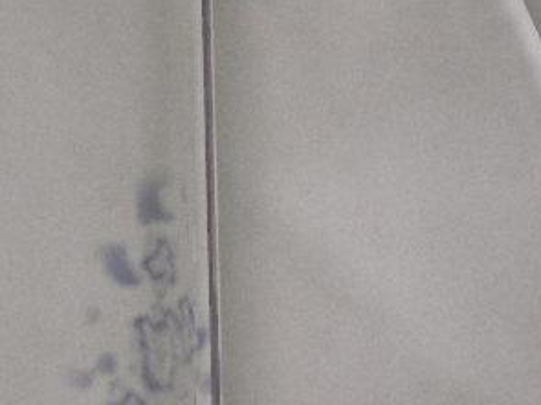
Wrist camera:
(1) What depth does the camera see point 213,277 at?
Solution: 15.4 cm.
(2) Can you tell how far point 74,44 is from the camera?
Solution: 17.8 cm.
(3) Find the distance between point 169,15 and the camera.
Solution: 16.9 cm.
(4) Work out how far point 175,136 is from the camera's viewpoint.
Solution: 16.7 cm.
